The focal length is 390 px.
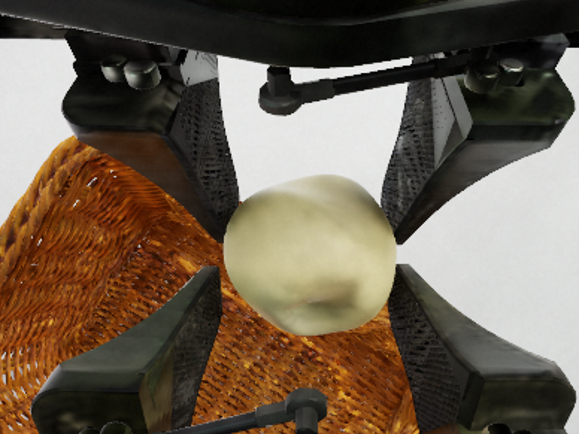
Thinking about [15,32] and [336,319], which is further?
[336,319]

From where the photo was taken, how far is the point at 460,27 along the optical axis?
64 mm

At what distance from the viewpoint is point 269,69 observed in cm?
6.8

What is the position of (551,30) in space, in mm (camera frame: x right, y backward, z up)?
(47, -68, 33)

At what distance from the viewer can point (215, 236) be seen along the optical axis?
13.7cm

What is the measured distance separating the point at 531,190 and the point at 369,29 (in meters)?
0.294

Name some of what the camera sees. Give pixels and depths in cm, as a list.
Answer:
- pale yellow lumpy food [333,276]: 11.0 cm

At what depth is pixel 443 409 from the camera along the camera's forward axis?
9.8cm

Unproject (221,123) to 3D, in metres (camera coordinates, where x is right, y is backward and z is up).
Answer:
(-0.022, -0.131, 0.031)

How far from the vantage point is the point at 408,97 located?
123mm

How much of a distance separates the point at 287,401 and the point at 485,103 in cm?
7.0

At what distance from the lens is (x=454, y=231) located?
0.296m

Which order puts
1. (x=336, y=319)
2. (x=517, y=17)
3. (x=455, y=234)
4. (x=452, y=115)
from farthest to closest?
1. (x=455, y=234)
2. (x=336, y=319)
3. (x=452, y=115)
4. (x=517, y=17)

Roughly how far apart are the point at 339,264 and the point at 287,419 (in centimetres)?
4.5

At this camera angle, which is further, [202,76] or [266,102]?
[202,76]

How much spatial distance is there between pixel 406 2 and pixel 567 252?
1.007ft

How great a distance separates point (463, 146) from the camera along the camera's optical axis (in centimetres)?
8.2

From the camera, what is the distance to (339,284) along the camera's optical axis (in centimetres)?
11.3
